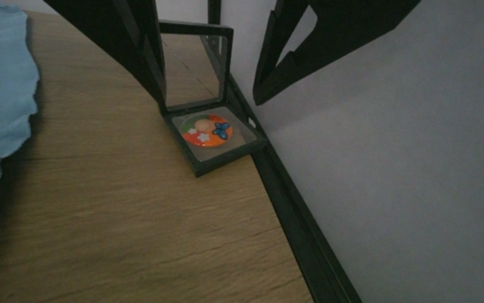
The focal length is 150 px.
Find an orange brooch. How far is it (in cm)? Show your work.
Pixel: (213, 133)
Opposite edges: (180, 130), (232, 130)
Size in the image = 232 - 180 = 52 px
Physical size ~ 4.2 cm
Depth = focal length * physical size / size in the image = 150 * 4.2 / 52 = 12.1 cm
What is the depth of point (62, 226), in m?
0.078
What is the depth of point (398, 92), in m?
0.086
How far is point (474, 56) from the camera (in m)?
0.063
